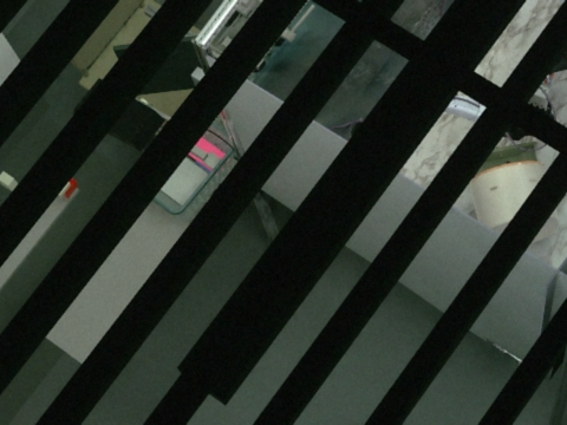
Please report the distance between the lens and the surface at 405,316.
17.8 ft
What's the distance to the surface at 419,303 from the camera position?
17.8 ft
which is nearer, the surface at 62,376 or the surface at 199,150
the surface at 199,150
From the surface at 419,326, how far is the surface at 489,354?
0.9 ft
